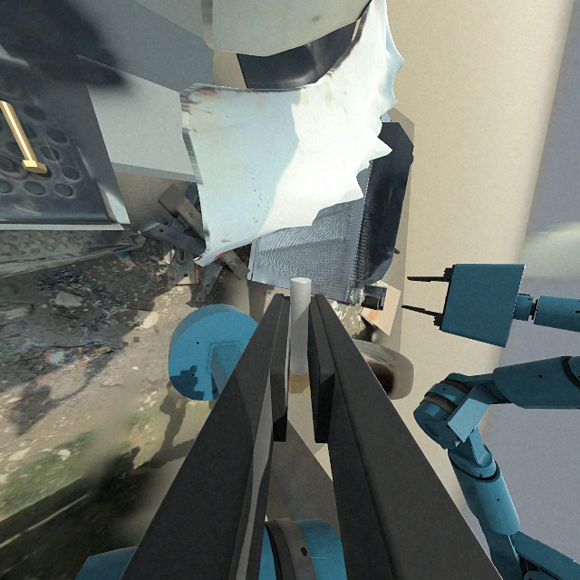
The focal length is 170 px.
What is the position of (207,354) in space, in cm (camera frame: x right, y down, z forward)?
(-48.1, 37.6, 97.3)

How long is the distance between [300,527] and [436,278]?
44.5 centimetres

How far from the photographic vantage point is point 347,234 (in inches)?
23.26

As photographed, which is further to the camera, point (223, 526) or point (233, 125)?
point (233, 125)

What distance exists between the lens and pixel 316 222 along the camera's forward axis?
730 millimetres

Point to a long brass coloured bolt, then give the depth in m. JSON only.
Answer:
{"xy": [23, 140], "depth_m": 0.178}

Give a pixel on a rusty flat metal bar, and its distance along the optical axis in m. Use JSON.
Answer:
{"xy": [175, 208], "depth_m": 0.940}

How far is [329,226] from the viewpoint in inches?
26.22

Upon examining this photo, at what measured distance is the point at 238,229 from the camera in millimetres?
129

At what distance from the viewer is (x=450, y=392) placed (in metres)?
0.360

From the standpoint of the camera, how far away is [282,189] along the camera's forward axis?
13.5cm

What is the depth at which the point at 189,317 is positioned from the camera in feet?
3.346

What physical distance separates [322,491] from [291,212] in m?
0.572

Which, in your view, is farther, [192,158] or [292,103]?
[292,103]

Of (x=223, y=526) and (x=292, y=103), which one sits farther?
(x=292, y=103)

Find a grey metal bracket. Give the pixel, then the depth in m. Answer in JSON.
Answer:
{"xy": [211, 275], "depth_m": 1.118}

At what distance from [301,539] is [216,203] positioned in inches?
8.96

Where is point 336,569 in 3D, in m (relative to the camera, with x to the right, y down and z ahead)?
(0.029, 0.171, 0.103)

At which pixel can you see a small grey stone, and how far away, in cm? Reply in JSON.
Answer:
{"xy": [75, 302], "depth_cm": 83.1}

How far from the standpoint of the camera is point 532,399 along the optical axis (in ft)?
0.896

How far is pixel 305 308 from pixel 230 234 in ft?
0.320

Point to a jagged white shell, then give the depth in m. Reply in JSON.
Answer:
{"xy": [323, 146], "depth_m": 0.143}
